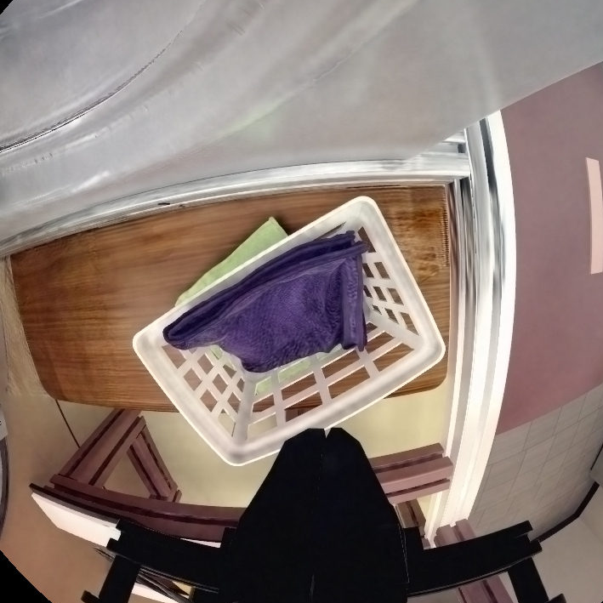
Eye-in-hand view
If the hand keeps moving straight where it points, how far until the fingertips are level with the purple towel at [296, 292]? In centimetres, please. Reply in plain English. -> 10.2 centimetres from the fingertips.
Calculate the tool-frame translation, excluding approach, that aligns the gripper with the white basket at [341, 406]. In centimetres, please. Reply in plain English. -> To center the white basket at [341, 406] on the tool axis, the gripper moves 1.0 centimetres to the right and 4.4 centimetres down.
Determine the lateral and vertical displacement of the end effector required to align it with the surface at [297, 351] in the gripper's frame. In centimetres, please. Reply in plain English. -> The sideways and vertical offset from the gripper's axis to the surface at [297, 351] is 1.8 centimetres to the left and 3.3 centimetres down.
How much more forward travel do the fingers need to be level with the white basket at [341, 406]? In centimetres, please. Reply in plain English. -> About 6.5 centimetres along the axis.
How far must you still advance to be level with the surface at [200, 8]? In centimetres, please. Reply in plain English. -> 1.1 centimetres more.
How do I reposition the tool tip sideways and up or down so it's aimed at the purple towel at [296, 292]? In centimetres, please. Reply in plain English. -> Move 1.6 centimetres to the left and 1.2 centimetres up to align with the purple towel at [296, 292].
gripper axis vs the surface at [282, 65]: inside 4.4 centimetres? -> no
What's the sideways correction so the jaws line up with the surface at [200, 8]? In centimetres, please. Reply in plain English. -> 3.4 centimetres to the left.
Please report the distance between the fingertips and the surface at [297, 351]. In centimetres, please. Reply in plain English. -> Around 11.4 centimetres, I'd say.
